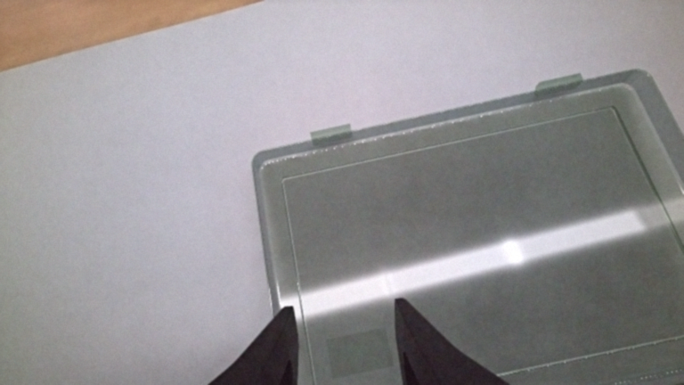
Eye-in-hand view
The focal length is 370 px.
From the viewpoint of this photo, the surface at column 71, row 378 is 18.5cm away.
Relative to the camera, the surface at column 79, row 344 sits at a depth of 18.8cm.
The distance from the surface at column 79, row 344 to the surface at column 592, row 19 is 31.8cm.
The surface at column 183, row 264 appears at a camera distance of 19.2cm.
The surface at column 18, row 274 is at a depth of 19.4cm.
